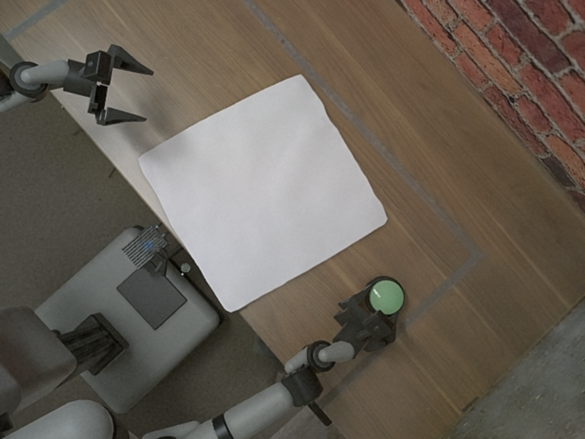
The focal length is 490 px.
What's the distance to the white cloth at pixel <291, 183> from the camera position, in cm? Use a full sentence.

The photo places the white cloth at pixel <291, 183> at a depth of 107 cm.

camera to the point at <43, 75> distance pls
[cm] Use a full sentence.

From where the picture was taken, the point at <43, 75> is about 81 cm away.

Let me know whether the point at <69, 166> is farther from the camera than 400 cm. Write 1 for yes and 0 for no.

0

